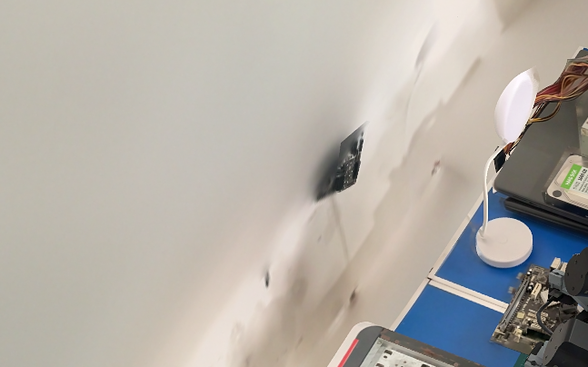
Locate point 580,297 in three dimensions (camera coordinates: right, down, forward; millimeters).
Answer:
(417, 166, 2283)

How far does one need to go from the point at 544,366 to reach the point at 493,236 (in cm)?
68.1

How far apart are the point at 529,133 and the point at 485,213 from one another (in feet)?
0.721

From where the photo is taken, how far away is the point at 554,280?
2288mm

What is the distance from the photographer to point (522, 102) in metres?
2.516

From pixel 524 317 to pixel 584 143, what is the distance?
0.324m

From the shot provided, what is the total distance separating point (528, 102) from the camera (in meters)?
2.514

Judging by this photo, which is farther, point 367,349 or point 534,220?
point 534,220

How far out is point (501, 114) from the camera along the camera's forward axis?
250.5cm

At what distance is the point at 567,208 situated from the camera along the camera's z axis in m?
2.596

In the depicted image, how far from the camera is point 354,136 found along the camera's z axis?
8.946ft

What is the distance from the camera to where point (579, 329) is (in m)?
1.865

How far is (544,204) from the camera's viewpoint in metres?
2.629

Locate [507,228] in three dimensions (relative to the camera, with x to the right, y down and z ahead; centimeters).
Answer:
(35.9, 7.6, 263.5)

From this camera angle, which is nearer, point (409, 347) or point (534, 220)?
point (409, 347)

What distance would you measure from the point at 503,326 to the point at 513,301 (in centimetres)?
4.8

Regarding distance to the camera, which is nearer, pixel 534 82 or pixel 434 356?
pixel 434 356
